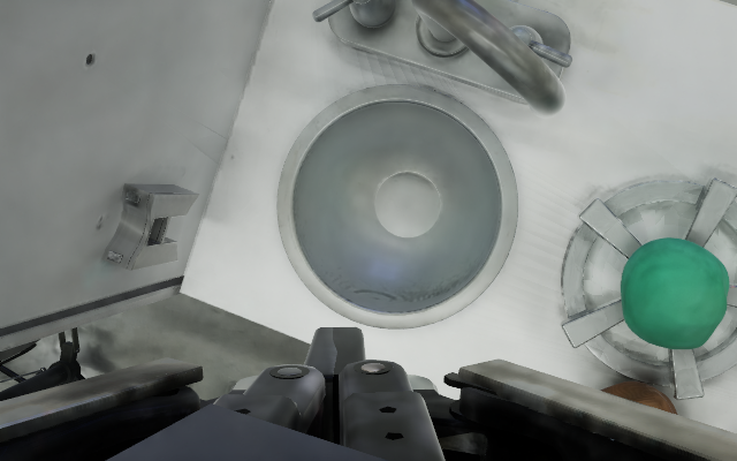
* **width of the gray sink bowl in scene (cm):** 16.5
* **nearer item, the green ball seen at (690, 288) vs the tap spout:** tap spout
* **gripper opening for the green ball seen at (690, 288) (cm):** 6.0
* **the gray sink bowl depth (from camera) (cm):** 65.7
